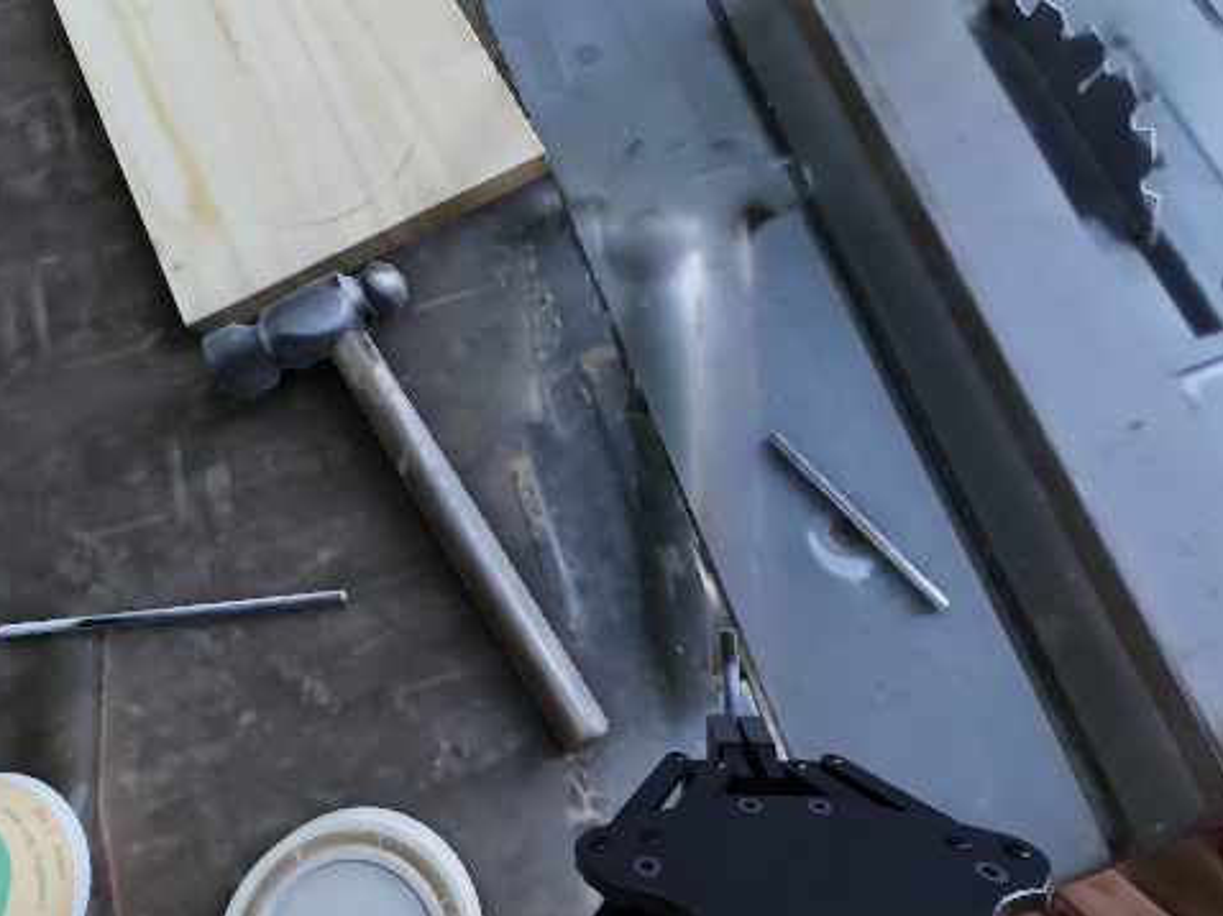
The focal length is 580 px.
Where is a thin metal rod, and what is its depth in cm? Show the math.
Location: (791, 454)
Endpoints: (770, 432), (946, 608)
Apparent size = √((946 − 770)² + (608 − 432)²) = 249 px
True size ≈ 11.1 cm
Distance = focal length × true size ÷ apparent size = 580 × 11.1 ÷ 249 = 25.9 cm
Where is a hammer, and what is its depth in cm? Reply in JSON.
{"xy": [308, 321], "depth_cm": 27.9}
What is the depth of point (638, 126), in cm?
32.9
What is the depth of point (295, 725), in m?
0.271
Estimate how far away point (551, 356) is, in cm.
30.5
